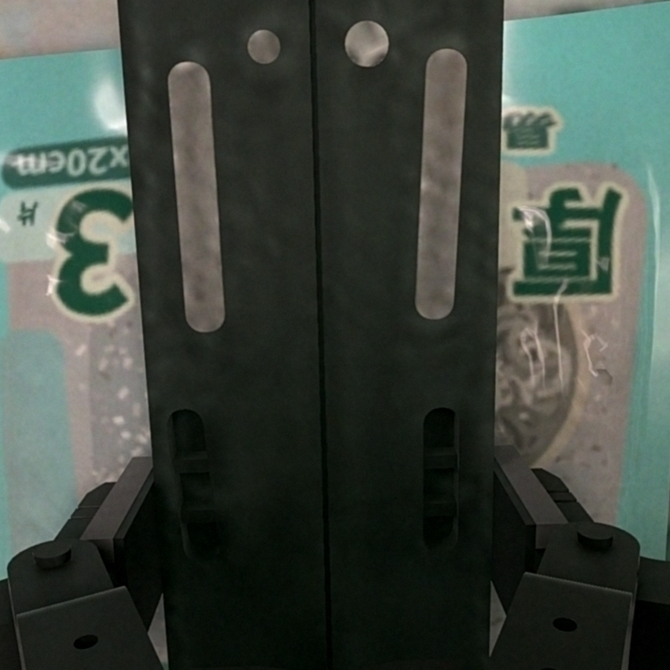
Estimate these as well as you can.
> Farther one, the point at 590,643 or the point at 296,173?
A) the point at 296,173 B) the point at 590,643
A
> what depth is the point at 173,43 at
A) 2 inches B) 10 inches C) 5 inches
C
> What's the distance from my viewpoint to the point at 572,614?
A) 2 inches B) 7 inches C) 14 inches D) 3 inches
D
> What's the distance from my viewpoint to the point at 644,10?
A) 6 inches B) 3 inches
A
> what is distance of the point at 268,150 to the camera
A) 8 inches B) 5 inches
B
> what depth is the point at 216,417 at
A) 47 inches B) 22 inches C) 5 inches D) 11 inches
C
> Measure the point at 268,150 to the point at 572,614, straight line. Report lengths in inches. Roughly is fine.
3 inches
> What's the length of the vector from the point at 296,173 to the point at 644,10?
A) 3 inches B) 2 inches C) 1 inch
A
